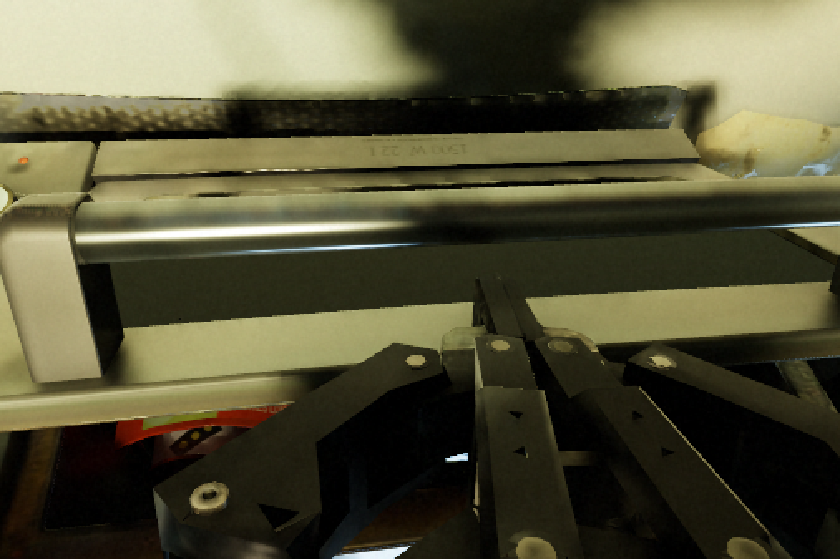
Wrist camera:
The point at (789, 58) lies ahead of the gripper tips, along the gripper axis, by 251mm.
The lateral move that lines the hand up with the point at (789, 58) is 236mm to the right.
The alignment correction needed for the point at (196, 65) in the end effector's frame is 134mm to the left and 53mm up.
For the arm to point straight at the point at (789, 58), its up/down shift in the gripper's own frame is 53mm up.
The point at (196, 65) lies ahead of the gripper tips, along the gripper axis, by 205mm.
